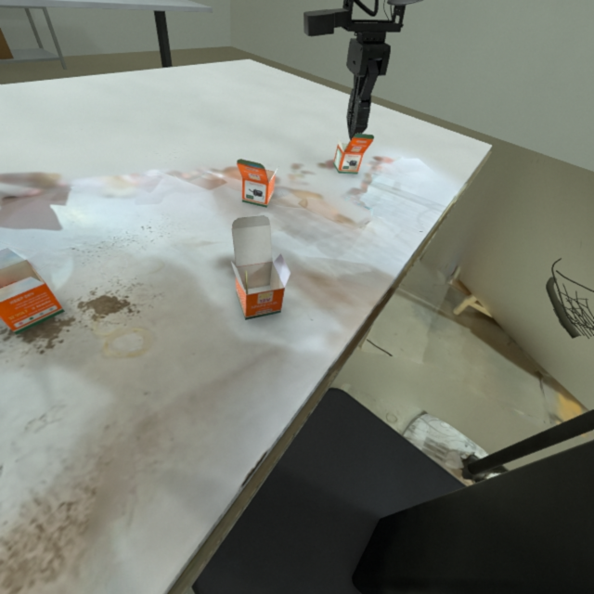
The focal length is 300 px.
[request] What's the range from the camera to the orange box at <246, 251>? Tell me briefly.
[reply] Roughly 36.9 centimeters from the viewpoint.
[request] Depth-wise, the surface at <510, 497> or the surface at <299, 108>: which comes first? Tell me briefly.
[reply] The surface at <510, 497>, it seems.
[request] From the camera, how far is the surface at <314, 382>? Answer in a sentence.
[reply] The camera is 33.6 centimeters from the surface at <314, 382>.
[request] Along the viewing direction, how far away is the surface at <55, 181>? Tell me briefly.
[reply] Looks like 51.8 centimeters.
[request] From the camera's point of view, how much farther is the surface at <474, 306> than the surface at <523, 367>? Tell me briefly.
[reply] Looks like 24.6 centimeters.
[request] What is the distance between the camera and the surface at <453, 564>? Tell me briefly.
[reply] 35.9 centimeters.
